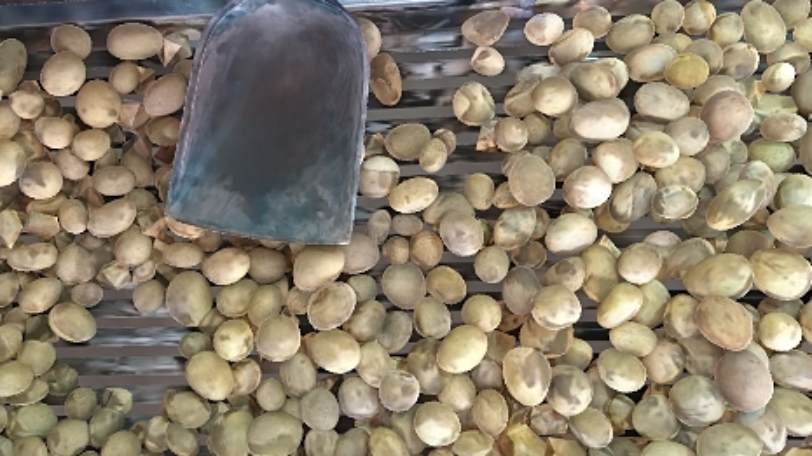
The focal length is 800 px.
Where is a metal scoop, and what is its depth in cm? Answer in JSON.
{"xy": [248, 145], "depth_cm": 81.5}
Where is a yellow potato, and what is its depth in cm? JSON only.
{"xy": [528, 366], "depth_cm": 73.0}
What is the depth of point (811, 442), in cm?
74.0
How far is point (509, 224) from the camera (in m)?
0.778
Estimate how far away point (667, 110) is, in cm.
75.4
